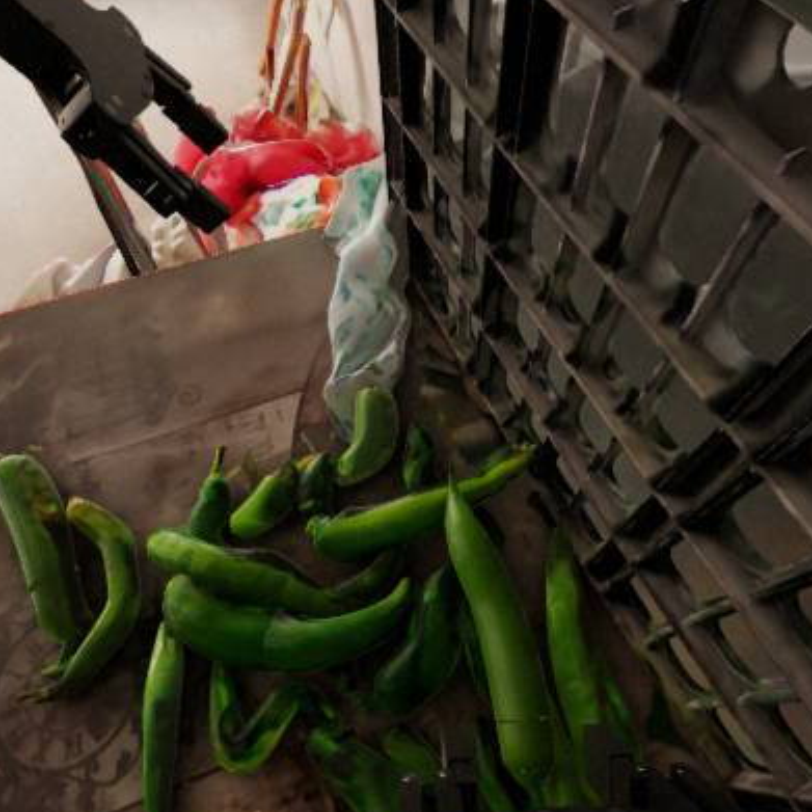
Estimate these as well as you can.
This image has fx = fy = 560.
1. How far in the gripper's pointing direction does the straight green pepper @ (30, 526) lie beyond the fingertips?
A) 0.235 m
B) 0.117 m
B) 0.117 m
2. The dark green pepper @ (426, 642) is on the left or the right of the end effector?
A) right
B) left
B) left
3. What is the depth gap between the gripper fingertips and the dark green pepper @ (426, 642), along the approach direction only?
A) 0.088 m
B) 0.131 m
A) 0.088 m
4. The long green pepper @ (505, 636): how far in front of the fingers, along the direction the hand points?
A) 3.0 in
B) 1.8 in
A) 3.0 in
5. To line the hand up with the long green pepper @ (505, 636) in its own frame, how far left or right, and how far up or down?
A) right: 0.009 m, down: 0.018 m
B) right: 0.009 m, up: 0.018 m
B) right: 0.009 m, up: 0.018 m
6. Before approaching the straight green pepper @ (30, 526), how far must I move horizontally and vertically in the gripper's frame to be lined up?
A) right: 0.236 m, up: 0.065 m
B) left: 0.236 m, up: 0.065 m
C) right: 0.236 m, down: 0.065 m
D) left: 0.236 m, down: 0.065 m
B) left: 0.236 m, up: 0.065 m
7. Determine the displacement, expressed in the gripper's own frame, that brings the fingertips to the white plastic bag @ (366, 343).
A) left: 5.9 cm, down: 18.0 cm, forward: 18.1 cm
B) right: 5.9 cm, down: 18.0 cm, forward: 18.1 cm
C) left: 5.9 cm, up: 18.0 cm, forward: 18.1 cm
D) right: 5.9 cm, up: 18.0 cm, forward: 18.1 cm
C) left: 5.9 cm, up: 18.0 cm, forward: 18.1 cm
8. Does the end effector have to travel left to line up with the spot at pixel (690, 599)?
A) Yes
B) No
B) No
